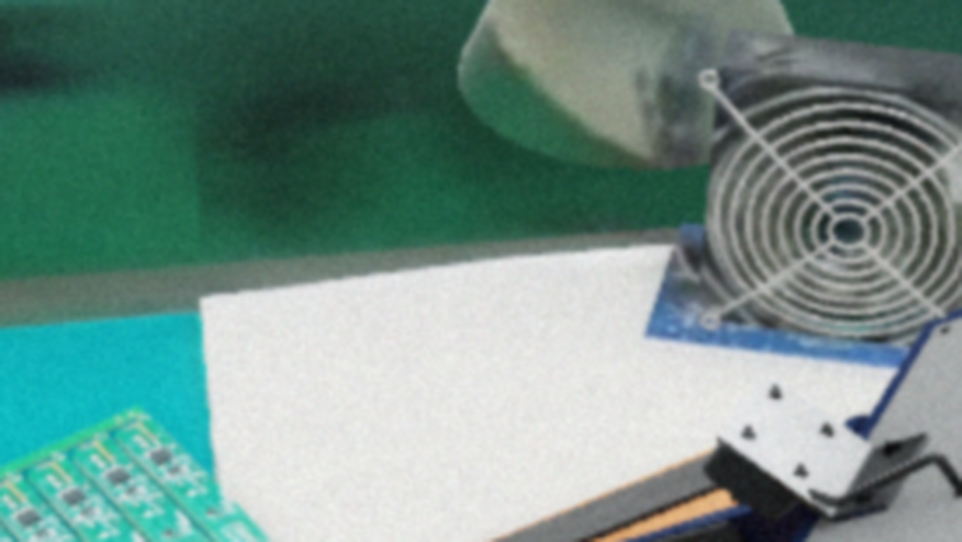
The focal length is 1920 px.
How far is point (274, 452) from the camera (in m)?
0.684
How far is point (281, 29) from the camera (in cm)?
92.1
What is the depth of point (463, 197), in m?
0.817
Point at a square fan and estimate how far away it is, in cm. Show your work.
Position in the image: (897, 229)
Opposite edges: (839, 338), (867, 42)
Span in the image = sqrt((867 - 839)^2 + (338 - 42)^2) = 297 px
True span: about 11.2 cm
Depth = focal length * true span / span in the image = 1920 * 11.2 / 297 = 72.4 cm
